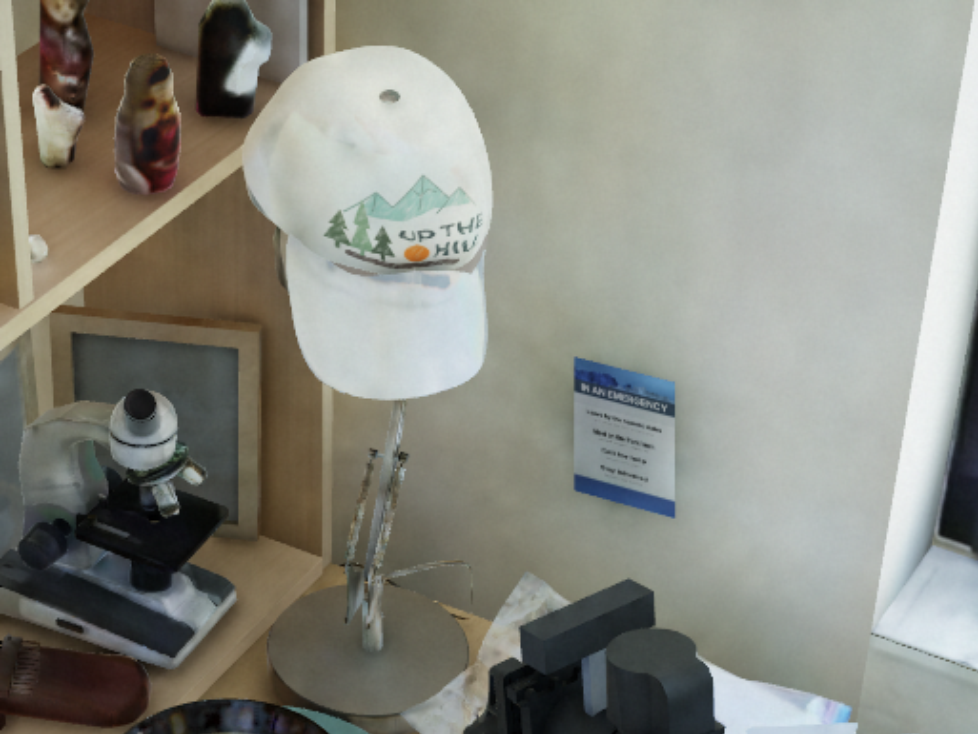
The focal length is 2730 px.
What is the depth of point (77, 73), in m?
2.08
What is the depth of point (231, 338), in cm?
234.9
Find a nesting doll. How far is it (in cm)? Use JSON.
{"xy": [161, 147], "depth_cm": 200.3}
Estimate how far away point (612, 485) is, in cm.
248.7
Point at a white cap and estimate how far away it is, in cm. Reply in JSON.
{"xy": [393, 161], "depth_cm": 190.7}
